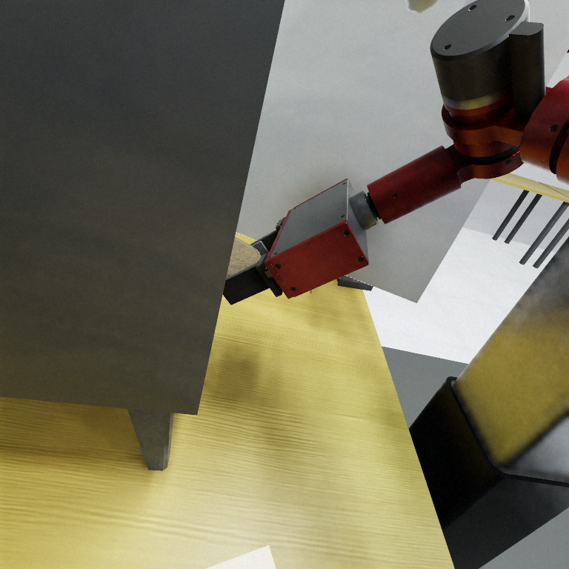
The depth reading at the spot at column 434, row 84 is 42 cm.
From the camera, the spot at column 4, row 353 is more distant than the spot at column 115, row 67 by 10 cm.
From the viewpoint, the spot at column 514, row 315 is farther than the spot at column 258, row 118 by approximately 29 cm.
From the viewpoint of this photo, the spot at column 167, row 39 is 16 cm away.
